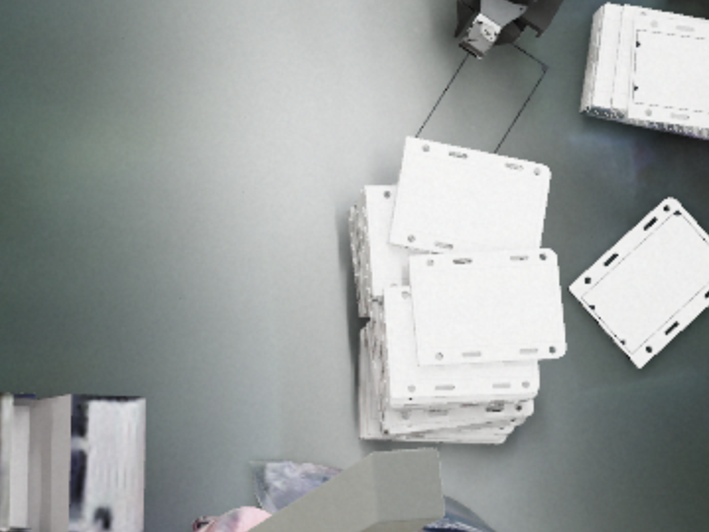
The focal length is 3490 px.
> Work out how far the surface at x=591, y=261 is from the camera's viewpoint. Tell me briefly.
Approximately 3.43 meters.
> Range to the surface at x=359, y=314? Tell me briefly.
Roughly 3.37 meters from the viewpoint.
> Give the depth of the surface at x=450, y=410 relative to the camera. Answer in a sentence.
The surface at x=450, y=410 sits about 3.32 meters away.
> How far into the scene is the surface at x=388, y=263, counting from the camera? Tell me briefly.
3.31 meters.
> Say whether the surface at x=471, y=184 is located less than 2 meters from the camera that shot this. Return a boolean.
false
